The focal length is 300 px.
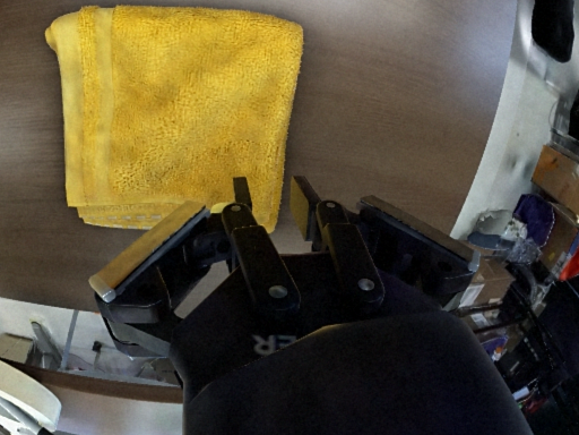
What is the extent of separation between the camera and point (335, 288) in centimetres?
8.9

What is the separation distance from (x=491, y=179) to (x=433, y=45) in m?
1.350

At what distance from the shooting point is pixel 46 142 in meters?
0.185

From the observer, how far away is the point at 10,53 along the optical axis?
138 mm

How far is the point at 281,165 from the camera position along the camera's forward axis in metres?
0.239

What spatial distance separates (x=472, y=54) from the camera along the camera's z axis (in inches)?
8.95

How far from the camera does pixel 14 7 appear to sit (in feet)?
0.392

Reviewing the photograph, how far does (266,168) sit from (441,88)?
18.0 centimetres

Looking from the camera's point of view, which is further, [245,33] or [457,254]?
[245,33]

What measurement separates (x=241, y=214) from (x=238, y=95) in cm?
10.5

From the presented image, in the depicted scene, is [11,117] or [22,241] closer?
[11,117]

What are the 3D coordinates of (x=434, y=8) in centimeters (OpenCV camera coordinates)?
(13.4, -17.5, 20.0)

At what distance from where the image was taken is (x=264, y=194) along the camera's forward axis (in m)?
0.228

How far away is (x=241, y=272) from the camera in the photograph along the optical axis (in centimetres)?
9.3

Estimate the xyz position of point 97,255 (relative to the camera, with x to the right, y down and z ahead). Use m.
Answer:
(-0.185, 0.037, 0.251)

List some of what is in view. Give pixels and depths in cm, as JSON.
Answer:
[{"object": "yellow towel", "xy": [221, 94], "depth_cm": 18.0}]

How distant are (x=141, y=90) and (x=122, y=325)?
160 mm

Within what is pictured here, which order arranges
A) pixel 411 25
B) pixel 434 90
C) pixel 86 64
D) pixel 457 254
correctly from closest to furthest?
pixel 457 254
pixel 86 64
pixel 411 25
pixel 434 90
